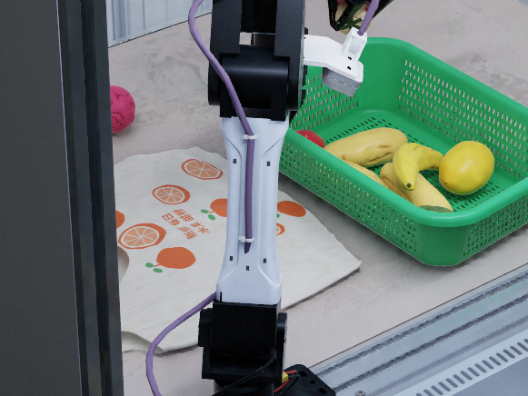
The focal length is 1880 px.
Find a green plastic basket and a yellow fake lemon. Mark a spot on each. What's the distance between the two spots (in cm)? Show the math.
Green plastic basket: pixel (432, 236), depth ≈ 217.9 cm
Yellow fake lemon: pixel (473, 172), depth ≈ 231.0 cm
Gap across the image ≈ 9.2 cm
Depth gap = 231.0 - 217.9 = 13.1 cm
Distance = sqrt(gap across the image^2 + depth gap^2) = sqrt(9.2^2 + 13.1^2) = 16.0 cm
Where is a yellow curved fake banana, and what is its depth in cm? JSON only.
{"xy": [412, 163], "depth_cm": 226.0}
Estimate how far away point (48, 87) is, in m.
1.282
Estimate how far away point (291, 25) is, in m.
1.823
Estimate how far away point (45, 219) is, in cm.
136.1
